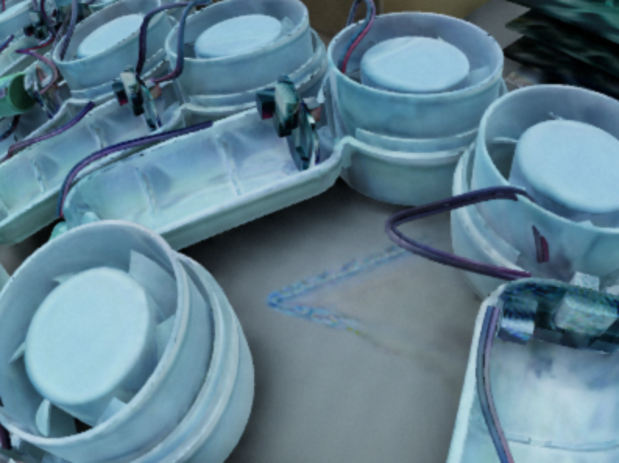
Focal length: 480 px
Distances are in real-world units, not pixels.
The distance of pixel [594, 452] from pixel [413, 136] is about 7 centimeters.
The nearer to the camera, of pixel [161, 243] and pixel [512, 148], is pixel [161, 243].
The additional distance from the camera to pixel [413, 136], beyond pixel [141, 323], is 3 centimeters.
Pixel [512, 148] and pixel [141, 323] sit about 8 centimeters from each other.
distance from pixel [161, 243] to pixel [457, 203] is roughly 5 centimeters
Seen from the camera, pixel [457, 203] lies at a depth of 7 centimeters.
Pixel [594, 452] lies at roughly 6 centimeters from the camera.
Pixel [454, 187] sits 9 centimeters from the camera.
